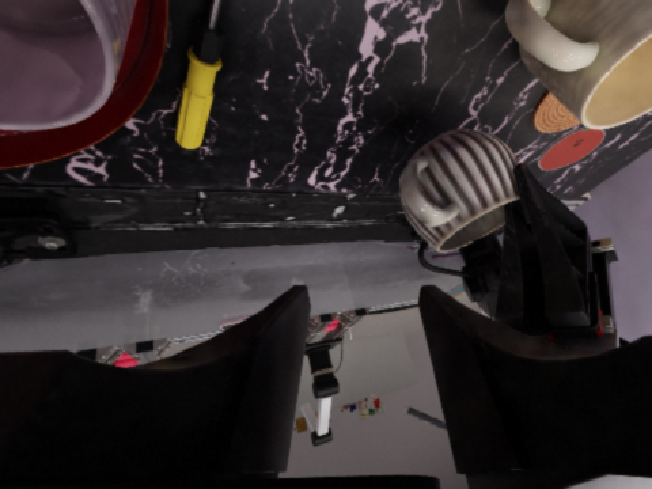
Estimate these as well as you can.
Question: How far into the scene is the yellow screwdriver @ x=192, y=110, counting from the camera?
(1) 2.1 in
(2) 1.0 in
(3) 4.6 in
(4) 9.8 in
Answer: (4) 9.8 in

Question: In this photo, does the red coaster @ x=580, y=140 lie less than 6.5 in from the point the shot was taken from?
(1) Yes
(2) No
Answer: (2) No

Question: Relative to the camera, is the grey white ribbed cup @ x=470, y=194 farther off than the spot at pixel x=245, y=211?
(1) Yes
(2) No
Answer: (2) No

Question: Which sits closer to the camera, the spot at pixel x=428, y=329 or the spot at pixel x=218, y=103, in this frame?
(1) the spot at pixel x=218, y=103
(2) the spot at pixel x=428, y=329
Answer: (2) the spot at pixel x=428, y=329

